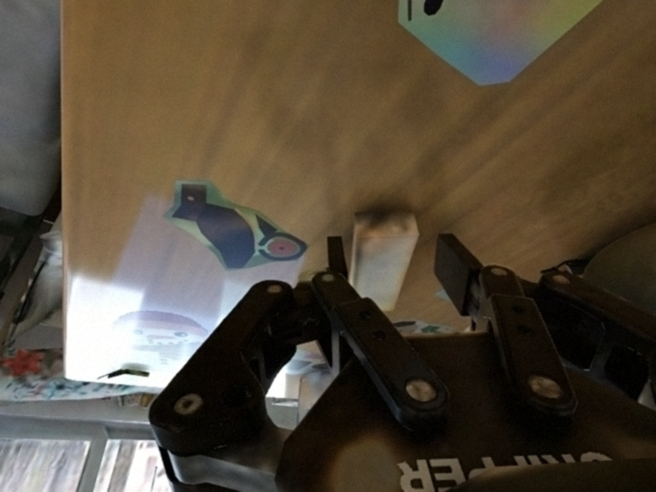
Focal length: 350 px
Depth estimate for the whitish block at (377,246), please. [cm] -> Close to 15.1 centimetres.
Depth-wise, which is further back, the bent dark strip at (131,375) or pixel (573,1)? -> The bent dark strip at (131,375) is deeper.
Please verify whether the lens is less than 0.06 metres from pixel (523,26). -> no
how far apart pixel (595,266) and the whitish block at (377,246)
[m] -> 0.118 metres or so.
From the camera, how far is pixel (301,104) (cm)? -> The depth is 11.1 centimetres.
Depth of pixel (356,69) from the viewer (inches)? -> 4.0 inches or so.
